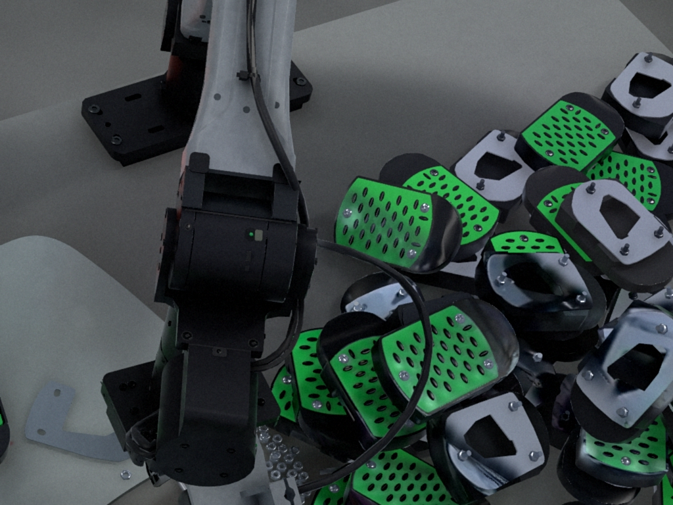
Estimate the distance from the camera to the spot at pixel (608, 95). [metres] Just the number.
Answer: 1.46
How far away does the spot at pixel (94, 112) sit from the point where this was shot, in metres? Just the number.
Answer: 1.35
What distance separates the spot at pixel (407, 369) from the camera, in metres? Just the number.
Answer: 1.12
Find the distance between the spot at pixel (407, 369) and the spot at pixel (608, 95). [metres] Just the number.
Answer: 0.46
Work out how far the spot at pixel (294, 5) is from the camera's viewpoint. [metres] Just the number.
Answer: 0.94
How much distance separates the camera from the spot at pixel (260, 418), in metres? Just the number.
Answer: 1.03
